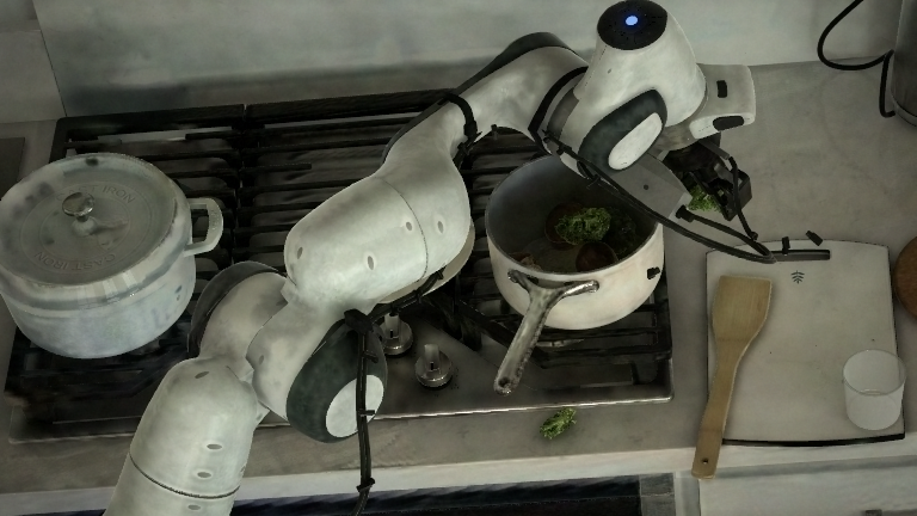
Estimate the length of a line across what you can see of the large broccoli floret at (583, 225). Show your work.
Real size ~ 6.4 cm
Edge pixels: (555, 229), (609, 222)
Apparent size = sqrt((609 - 555)**2 + (229 - 222)**2) = 54 px
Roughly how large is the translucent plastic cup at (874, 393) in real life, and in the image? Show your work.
Real size ~ 8.8 cm
Edge pixels: (874, 348), (874, 429)
Apparent size = 429 - 348 = 81 px
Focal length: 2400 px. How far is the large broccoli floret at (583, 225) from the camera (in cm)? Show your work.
Distance from the camera = focal length * real size / apparent size = 2400 * 6.4 / 54 = 284.4 cm
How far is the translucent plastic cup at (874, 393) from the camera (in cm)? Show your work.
Distance from the camera = focal length * real size / apparent size = 2400 * 8.8 / 81 = 260.7 cm
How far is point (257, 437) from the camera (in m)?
2.732
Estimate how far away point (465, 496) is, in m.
2.751
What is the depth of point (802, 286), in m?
2.793
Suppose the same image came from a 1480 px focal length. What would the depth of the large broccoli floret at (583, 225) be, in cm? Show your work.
Distance from the camera = focal length * real size / apparent size = 1480 * 6.4 / 54 = 175.4 cm
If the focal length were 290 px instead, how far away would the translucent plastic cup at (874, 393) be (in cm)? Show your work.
Distance from the camera = focal length * real size / apparent size = 290 * 8.8 / 81 = 31.5 cm
